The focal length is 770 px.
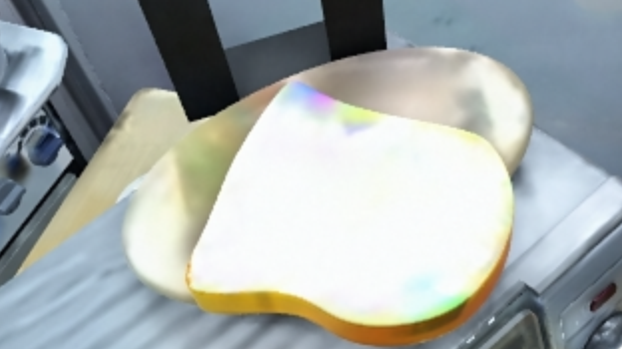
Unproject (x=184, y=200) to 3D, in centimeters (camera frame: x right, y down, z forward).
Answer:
(-6.4, 1.4, 39.0)

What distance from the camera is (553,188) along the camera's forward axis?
38.4cm

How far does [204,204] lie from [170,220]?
0.019 m

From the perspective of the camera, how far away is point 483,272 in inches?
12.16

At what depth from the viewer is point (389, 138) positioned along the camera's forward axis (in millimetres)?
362

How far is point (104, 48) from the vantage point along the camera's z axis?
140.3 cm

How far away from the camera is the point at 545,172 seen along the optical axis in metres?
0.391

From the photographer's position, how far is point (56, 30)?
138.5cm

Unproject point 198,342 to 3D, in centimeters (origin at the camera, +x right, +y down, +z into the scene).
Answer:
(-5.4, 8.0, 35.9)

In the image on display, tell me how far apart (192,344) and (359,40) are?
18.7 cm

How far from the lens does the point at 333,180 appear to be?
35.2 cm

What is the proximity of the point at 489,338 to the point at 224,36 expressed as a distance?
1.043 m

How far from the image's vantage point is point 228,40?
1328 millimetres

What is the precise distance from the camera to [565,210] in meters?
0.375

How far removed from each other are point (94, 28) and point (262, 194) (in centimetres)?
110.5

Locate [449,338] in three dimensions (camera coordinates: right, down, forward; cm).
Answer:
(6.2, 7.4, 34.1)
